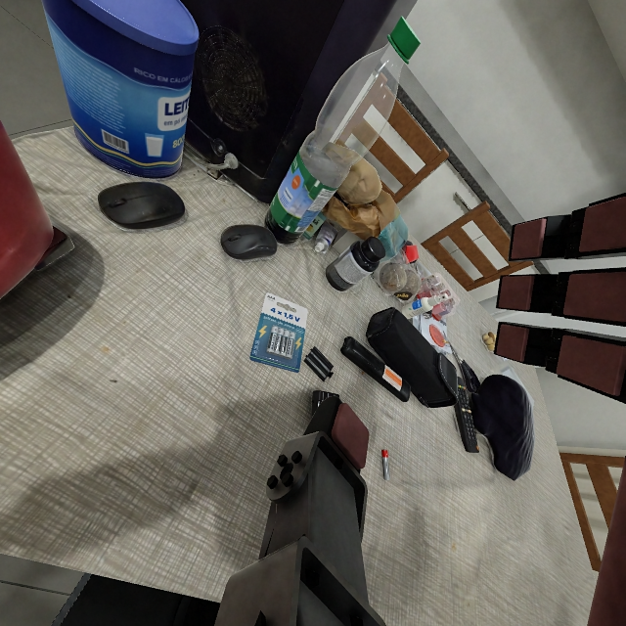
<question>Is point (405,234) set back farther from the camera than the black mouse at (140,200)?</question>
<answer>yep</answer>
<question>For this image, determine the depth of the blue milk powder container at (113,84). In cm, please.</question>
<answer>24.7</answer>
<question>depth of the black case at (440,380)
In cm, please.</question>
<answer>46.0</answer>
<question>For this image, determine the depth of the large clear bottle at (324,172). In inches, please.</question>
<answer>12.6</answer>
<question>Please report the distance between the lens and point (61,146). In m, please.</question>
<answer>0.300</answer>
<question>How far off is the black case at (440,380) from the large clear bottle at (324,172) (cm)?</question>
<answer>43.8</answer>
